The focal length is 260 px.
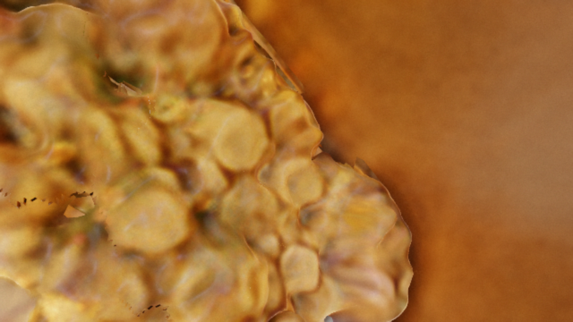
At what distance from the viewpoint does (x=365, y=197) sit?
0.14m

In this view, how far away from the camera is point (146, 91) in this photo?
0.401 feet

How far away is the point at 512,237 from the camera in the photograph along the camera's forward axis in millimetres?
101

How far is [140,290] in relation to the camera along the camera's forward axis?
0.311 feet

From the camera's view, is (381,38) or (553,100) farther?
(381,38)

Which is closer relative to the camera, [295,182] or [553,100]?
[553,100]

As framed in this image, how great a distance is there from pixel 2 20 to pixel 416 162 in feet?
0.57

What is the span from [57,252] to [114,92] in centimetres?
6.8

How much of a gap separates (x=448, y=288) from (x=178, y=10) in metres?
0.17

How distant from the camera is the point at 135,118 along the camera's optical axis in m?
0.10

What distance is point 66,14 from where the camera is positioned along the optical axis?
98 mm

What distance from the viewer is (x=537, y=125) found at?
0.244ft

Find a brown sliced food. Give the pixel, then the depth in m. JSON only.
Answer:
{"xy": [164, 201], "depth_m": 0.093}

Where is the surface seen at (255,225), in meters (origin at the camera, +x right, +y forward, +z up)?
(-0.015, 0.123, -0.031)

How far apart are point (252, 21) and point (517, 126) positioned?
12.0cm

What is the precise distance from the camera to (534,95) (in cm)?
7.0

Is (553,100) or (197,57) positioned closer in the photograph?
(553,100)

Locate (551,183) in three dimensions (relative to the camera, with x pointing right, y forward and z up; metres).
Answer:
(0.085, 0.082, -0.007)
